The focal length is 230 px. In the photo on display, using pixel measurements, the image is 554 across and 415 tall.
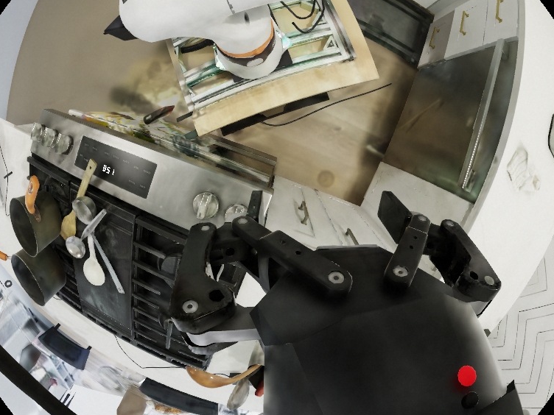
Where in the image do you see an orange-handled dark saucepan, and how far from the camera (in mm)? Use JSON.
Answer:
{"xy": [38, 215], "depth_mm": 355}

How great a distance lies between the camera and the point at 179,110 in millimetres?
1230

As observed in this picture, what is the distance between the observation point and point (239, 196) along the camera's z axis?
1.505 ft

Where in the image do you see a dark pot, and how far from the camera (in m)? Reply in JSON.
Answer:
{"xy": [44, 279], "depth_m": 0.405}

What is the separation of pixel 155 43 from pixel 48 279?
1432mm

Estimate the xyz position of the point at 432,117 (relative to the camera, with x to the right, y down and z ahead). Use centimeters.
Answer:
(67.3, -38.8, 78.7)

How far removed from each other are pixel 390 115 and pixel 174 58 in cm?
119.9

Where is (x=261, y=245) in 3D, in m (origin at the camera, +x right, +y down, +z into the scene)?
(-0.006, 0.016, 0.096)

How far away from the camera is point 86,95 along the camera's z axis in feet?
3.837

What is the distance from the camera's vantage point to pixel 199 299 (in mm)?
71

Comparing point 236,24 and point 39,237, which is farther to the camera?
point 39,237

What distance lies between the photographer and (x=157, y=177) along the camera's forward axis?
1.454 feet

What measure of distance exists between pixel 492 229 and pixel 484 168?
6.95 inches

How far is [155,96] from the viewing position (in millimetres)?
1197

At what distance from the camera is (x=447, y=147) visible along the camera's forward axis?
661mm

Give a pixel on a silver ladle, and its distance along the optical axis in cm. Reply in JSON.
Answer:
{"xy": [74, 243], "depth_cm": 46.4}

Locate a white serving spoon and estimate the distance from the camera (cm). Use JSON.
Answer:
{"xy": [93, 274], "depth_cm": 48.5}

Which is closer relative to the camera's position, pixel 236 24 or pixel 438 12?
pixel 236 24

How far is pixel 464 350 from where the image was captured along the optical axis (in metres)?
0.029

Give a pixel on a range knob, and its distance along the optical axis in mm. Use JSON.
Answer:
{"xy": [51, 141], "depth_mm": 392}

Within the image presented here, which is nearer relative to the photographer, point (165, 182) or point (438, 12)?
point (165, 182)

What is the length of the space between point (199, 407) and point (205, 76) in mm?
1415
